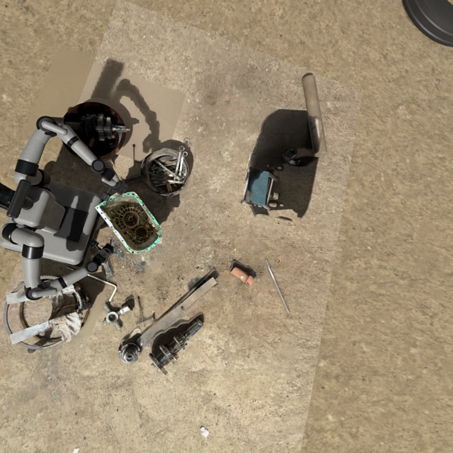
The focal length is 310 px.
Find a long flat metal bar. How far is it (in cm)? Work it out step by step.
Pixel: (167, 320)
Endpoints: (136, 344), (214, 279)
Size in pixels = √((214 - 136)² + (344 - 279)²) = 102 px
Actual size ≈ 67.5 cm
Distance from the camera = focal length · actual size / size in pixels = 310 · 67.5 / 102 = 205.1 cm
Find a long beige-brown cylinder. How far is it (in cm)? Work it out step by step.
Pixel: (319, 140)
Endpoints: (307, 75), (321, 156)
Size in pixels = √((321 - 307)² + (156 - 75)²) = 82 px
Actual size ≈ 69.7 cm
Distance from the camera = focal length · actual size / size in pixels = 310 · 69.7 / 82 = 263.5 cm
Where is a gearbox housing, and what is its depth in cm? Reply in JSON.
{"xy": [116, 217], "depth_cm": 212.8}
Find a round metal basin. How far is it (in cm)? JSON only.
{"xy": [167, 158], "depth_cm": 231.7}
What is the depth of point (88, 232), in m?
1.973
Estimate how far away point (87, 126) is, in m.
2.027
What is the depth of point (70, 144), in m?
1.498
